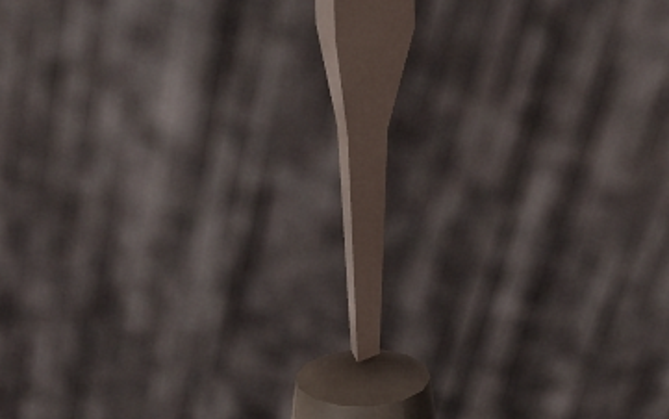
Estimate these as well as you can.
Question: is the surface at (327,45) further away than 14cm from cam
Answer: nope

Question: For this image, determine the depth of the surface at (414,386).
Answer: The surface at (414,386) sits about 9.1cm away.

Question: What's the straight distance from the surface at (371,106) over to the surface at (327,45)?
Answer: I get 0.6cm.

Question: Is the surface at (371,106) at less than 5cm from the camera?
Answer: nope

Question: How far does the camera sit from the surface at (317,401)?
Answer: Depth: 8.9cm.

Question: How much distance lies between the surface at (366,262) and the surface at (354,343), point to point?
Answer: approx 0.8cm

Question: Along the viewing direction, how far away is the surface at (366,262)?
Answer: 9.0cm or so.

